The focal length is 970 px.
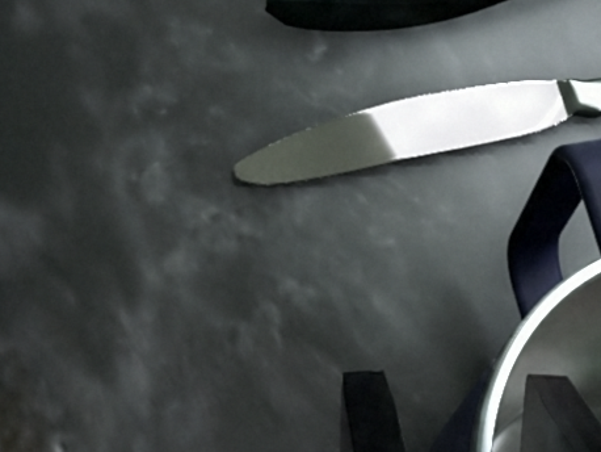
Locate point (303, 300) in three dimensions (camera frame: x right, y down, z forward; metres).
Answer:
(0.001, 0.021, 0.273)

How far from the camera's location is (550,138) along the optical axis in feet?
0.963

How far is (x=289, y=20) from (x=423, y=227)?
3.00 inches

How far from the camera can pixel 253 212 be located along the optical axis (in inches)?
11.15

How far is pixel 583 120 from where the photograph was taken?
11.66 inches

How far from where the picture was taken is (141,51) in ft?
1.000

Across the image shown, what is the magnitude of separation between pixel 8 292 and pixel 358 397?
15.0cm

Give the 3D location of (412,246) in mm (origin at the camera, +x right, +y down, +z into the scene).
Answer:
(32, 6, 279)

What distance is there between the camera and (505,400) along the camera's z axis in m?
0.229

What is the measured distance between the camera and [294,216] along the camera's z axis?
28.3 cm

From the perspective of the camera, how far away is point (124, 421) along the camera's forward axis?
0.259 metres

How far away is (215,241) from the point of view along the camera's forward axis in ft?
0.918

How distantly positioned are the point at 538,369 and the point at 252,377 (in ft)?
0.264

